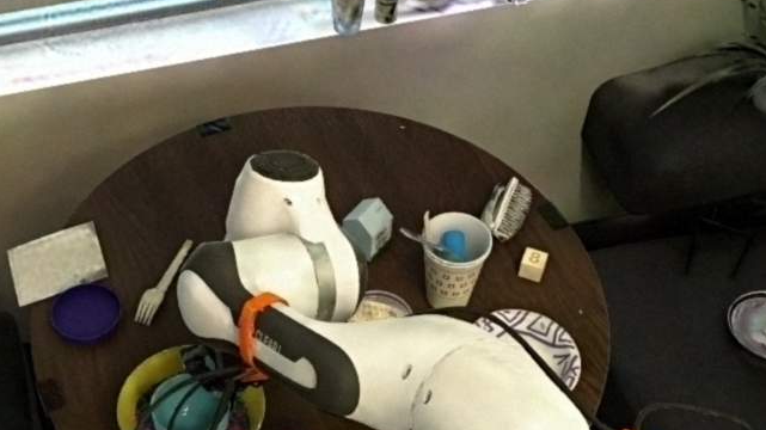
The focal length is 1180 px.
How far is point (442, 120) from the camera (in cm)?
253.1
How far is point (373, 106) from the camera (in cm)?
244.4
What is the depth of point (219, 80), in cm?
227.6
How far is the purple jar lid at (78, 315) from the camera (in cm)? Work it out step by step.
Physical span ≈ 9.4 cm
Opposite edges: (52, 325), (120, 302)
Span in the image = sqrt((120 - 52)^2 + (325 - 302)^2) = 72 px
Distance = focal length * physical span / span in the image = 1180 * 9.4 / 72 = 154.1 cm
